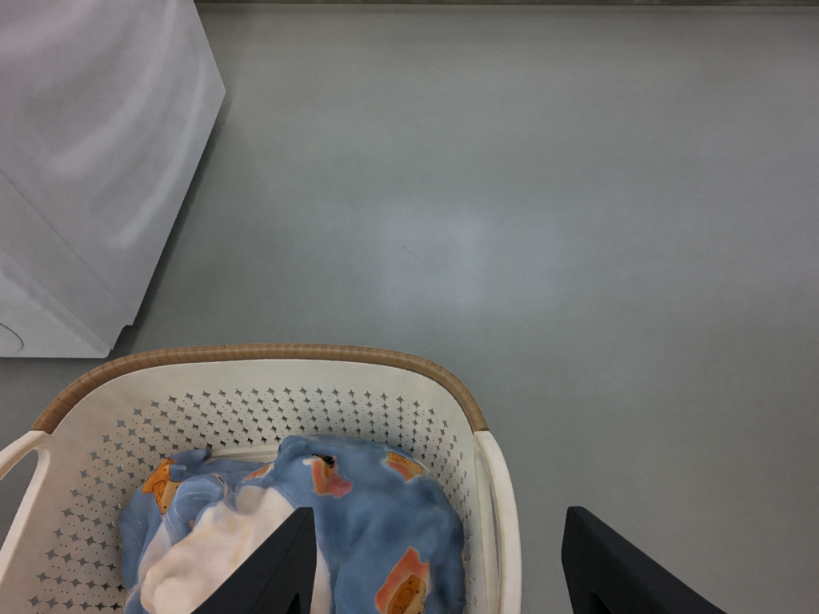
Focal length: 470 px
Do I correct left or right to get aligned with the blue clothes at pixel (381,511)? Answer in a sentence.
With respect to the fingers, the blue clothes at pixel (381,511) are located on the left.
Is the point at (732,536) left or right of the gripper, and by how much? Answer in a sentence.
Lining my fingers up with the point at (732,536) takes a sideways move of 26.6 cm to the right.
how far left-right is the point at (592,479) relative to the hand
Answer in a sentence.
The left-right offset of the point at (592,479) with respect to the end effector is 15.8 cm to the right.
From the fingertips, how far forward (along the gripper axis) is the blue clothes at pixel (381,511)? Answer in a sentence.
The axial distance from the jaws to the blue clothes at pixel (381,511) is 16.6 cm.
